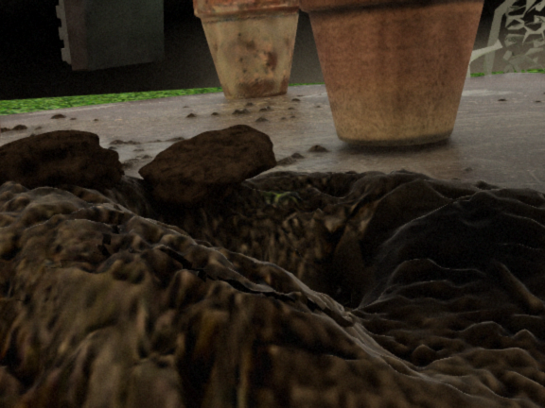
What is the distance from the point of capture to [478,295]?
149 mm

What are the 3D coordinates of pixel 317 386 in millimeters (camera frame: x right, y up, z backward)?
(6, -26, -102)

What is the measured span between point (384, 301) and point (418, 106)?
246 mm

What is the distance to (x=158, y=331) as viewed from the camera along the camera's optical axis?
10.7 centimetres

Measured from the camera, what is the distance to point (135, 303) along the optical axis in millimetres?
108

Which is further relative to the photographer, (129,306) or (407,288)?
(407,288)

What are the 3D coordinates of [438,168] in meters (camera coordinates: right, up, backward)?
(0.079, 0.017, -0.341)

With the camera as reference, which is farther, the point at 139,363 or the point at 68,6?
the point at 68,6

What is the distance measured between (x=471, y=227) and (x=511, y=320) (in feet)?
0.11

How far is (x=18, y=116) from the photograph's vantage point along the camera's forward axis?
0.84m

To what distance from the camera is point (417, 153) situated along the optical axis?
382 mm

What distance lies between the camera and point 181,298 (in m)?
0.11

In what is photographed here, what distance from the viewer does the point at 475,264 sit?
6.26 inches

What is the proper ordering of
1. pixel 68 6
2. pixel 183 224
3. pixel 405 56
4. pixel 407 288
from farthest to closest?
1. pixel 405 56
2. pixel 183 224
3. pixel 407 288
4. pixel 68 6

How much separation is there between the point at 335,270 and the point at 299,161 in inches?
7.81

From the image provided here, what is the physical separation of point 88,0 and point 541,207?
11.4cm

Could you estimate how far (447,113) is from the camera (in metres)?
0.39

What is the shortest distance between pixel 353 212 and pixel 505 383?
0.281ft

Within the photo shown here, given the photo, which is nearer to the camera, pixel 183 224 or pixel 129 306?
pixel 129 306

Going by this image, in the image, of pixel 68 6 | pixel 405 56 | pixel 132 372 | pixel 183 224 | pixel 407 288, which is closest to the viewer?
pixel 132 372

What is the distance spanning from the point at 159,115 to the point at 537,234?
1.602ft

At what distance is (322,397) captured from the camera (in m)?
0.10

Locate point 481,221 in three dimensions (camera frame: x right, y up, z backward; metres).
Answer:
(0.050, -0.004, -0.170)
